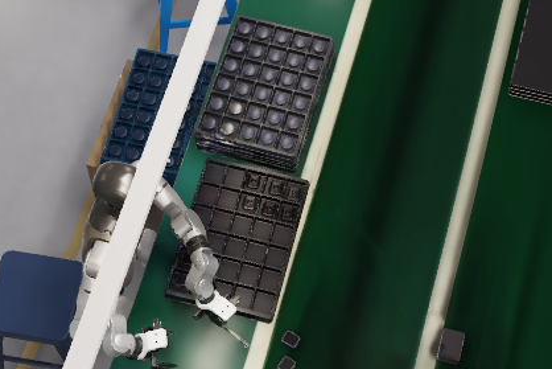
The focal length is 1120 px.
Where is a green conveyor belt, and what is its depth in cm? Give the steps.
Pixel: (367, 277)
Edge pixels: (291, 268), (427, 308)
Span in the image = √((427 - 291)² + (308 - 268)²) = 142 px
Actual span ≈ 40.0 cm
Depth = focal length · actual span / span in the image = 1120 · 40.0 / 142 = 315.5 cm
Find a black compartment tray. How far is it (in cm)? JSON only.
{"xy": [247, 262], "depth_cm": 320.6}
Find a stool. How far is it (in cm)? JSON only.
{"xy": [42, 295], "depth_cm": 352.5}
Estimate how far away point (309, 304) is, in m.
3.171
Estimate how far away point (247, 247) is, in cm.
323.9
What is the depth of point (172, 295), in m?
3.169
